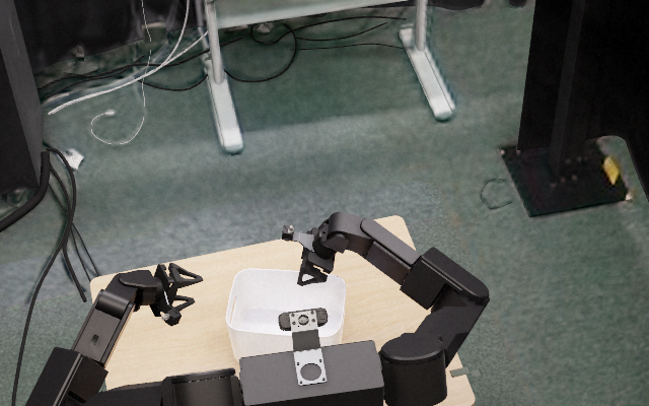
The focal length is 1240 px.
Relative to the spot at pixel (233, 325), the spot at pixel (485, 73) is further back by one hundred sixty-seven centimetres.
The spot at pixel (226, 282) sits three hundred five centimetres from the camera.
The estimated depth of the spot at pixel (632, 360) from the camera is three hundred sixty-seven centimetres.
